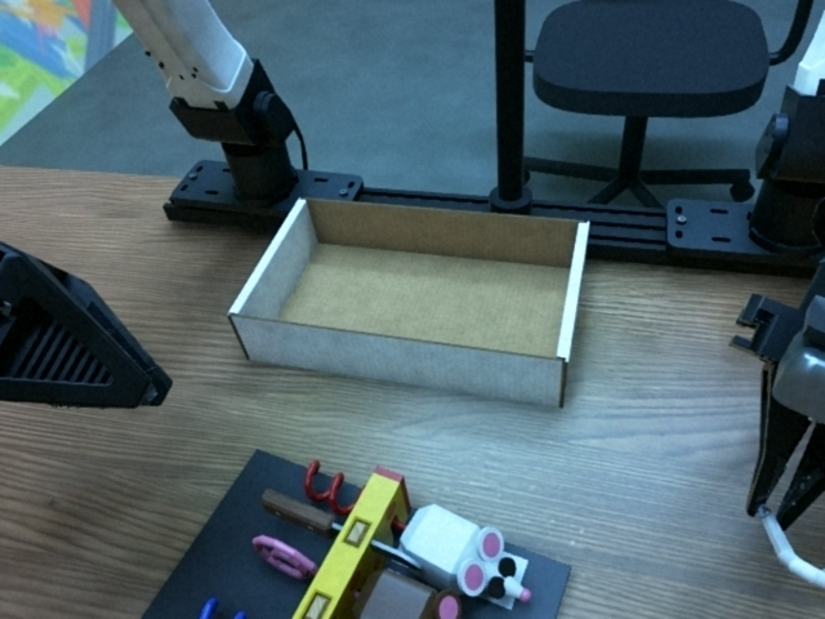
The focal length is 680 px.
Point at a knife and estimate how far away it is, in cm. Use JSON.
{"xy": [282, 502], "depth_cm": 44.6}
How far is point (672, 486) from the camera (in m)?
0.476
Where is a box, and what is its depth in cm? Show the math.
Position in the image: (362, 308)
Edges: (256, 267), (577, 315)
Size in the image = √((577 − 256)² + (315 − 267)²) = 325 px
True size ≈ 28.0 cm
Depth = focal length × true size / size in the image = 680 × 28.0 / 325 = 58.6 cm
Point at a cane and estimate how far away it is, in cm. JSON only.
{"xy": [794, 561], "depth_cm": 25.6}
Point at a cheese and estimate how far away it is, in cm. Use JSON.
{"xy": [370, 507], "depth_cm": 43.3}
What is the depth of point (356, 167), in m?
2.121
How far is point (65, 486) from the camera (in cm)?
53.2
